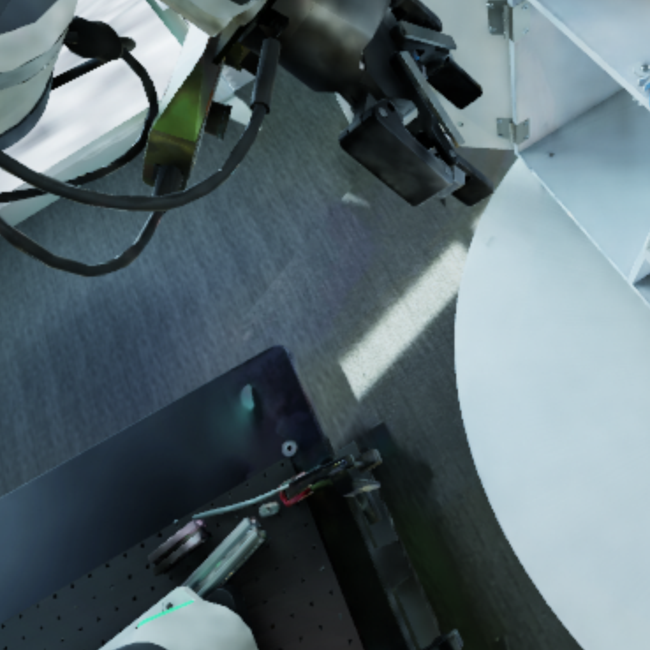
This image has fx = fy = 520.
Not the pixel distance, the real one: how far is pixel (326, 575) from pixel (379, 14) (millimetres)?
Roughly 587 mm
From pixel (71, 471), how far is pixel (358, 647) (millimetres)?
Roughly 461 mm
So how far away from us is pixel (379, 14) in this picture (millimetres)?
Roughly 240 mm
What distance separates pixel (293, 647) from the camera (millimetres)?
Roughly 629 mm
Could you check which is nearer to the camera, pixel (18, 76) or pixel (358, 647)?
Pixel (18, 76)
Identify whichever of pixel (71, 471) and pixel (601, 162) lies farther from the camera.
Pixel (71, 471)
